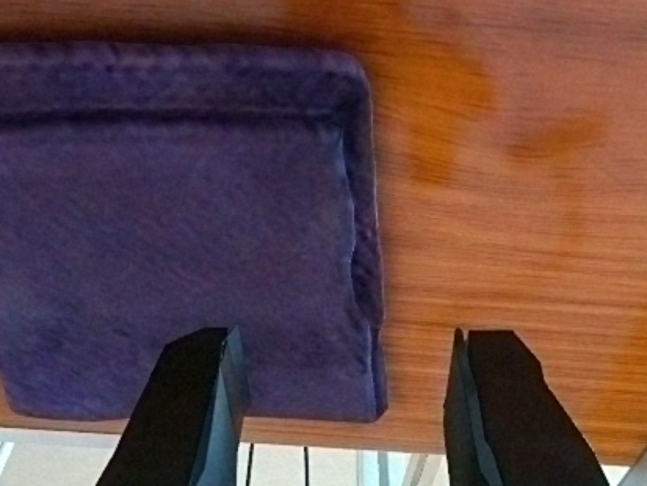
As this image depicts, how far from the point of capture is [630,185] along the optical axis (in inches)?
5.59

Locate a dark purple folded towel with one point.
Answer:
(121,187)

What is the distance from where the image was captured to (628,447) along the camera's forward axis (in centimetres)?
20.5

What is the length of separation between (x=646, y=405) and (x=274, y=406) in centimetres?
11.7

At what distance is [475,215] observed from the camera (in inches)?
5.83

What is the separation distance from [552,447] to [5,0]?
0.124 metres

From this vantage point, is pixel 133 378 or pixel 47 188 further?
pixel 133 378

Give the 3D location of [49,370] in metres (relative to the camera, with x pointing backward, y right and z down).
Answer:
(-0.170, -0.075, 0.035)

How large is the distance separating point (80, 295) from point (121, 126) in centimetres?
5.0

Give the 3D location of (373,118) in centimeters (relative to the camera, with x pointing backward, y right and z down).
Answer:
(-13.4, 1.1, -2.6)

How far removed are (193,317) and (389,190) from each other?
5.8 cm

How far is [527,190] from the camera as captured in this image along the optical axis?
14.4 centimetres

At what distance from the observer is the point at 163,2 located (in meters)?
0.121

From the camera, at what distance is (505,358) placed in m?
0.108

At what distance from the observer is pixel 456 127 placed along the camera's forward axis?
135mm

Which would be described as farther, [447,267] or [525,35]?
[447,267]

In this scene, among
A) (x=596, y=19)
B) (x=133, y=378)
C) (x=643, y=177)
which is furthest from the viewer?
(x=133, y=378)

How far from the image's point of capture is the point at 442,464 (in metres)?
0.248
